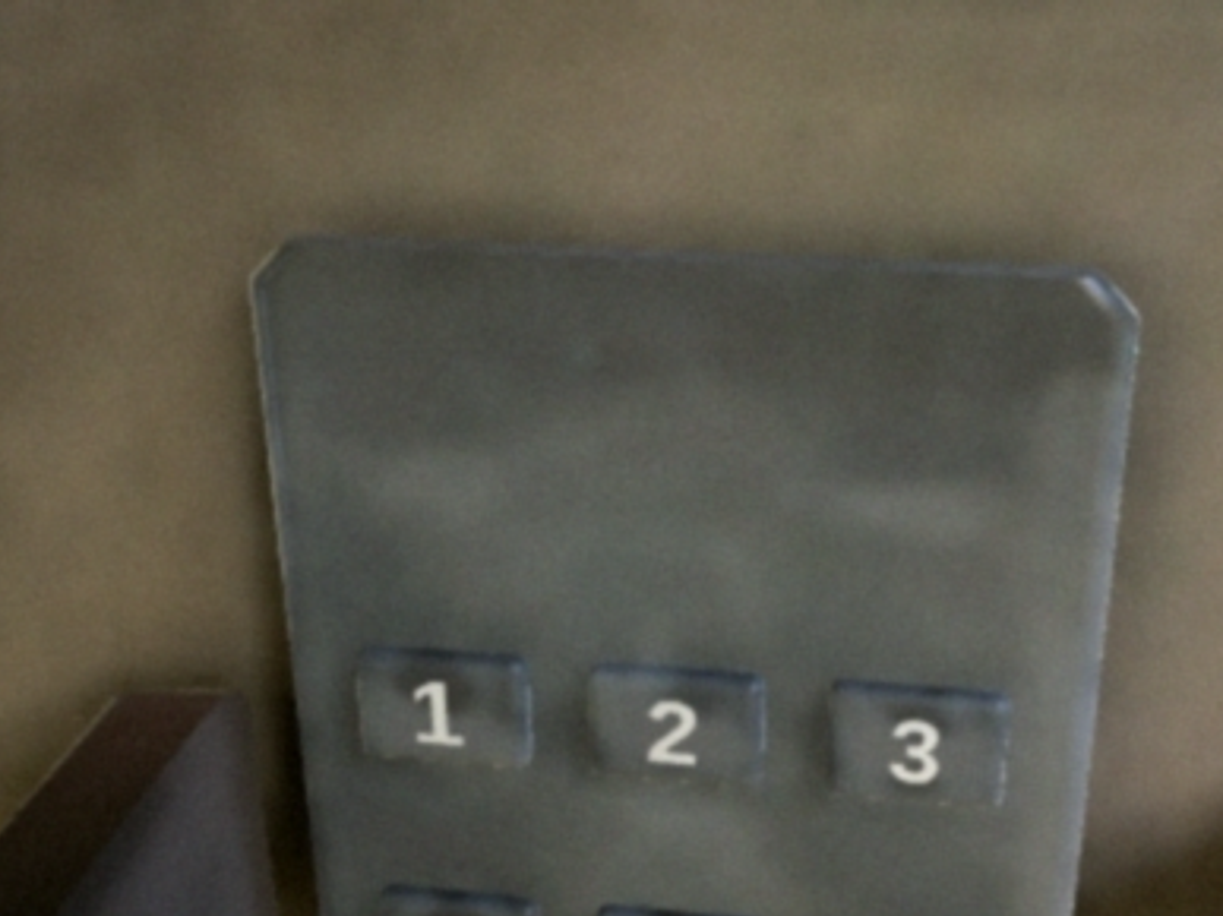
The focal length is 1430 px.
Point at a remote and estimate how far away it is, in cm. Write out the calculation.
Position in the image: (699, 506)
Edges: (288, 622), (1105, 622)
Size in pixels = 1105 - 288 = 817 px
Real size: about 4.3 cm
Depth = focal length * real size / size in pixels = 1430 * 4.3 / 817 = 7.5 cm
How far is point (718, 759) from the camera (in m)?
0.074
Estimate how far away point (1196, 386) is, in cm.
7.0
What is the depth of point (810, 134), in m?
0.066
